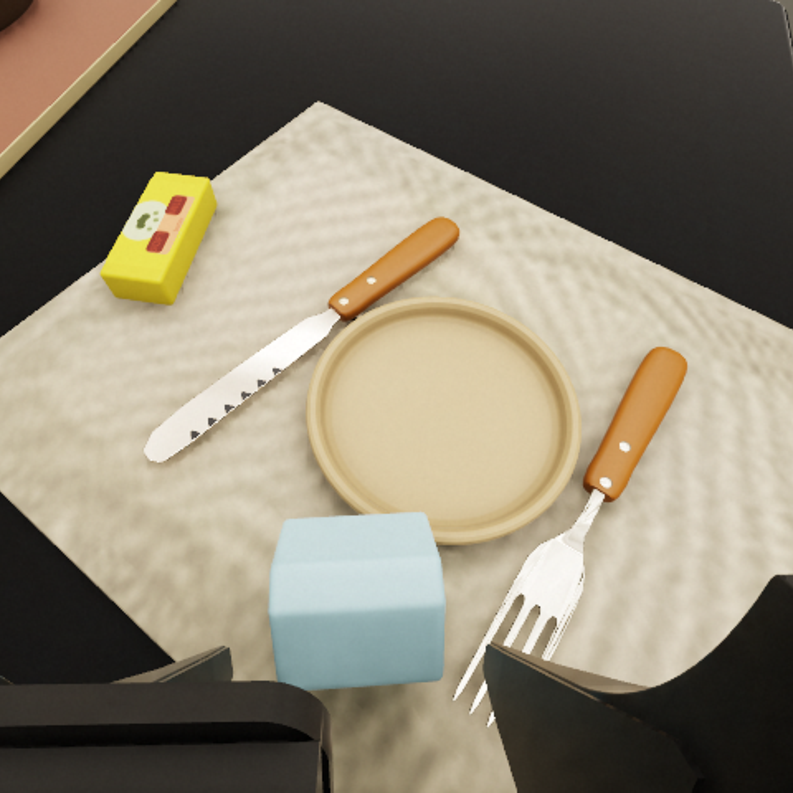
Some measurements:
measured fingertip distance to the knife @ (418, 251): 8.1 inches.
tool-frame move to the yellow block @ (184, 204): 3.8 inches left, 4.6 inches up and 7.6 inches forward.
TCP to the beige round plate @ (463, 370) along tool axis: 4.9 inches.
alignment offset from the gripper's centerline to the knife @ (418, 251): 1.3 inches right and 3.7 inches up.
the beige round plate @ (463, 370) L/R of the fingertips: Right.
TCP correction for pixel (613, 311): 5.5 inches right and 2.5 inches up.
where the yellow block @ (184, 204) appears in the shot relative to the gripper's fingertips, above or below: Above.
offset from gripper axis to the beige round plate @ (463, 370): 2.0 inches right and 1.7 inches up.
